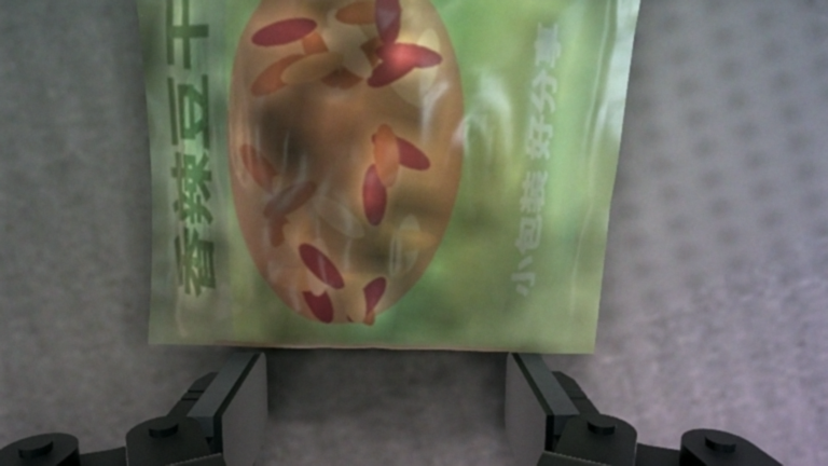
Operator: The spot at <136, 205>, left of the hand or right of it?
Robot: left
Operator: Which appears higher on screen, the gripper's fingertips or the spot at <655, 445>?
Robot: the gripper's fingertips
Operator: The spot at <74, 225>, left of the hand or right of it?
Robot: left
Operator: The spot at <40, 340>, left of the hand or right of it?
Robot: left
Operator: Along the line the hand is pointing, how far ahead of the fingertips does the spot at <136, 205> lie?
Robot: 5 mm
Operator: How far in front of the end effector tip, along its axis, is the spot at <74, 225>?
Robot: 5 mm
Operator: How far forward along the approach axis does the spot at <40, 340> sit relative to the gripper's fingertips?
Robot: 5 mm
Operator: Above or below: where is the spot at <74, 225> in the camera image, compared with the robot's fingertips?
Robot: above
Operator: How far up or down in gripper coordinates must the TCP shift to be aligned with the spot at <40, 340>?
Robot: 13 mm up
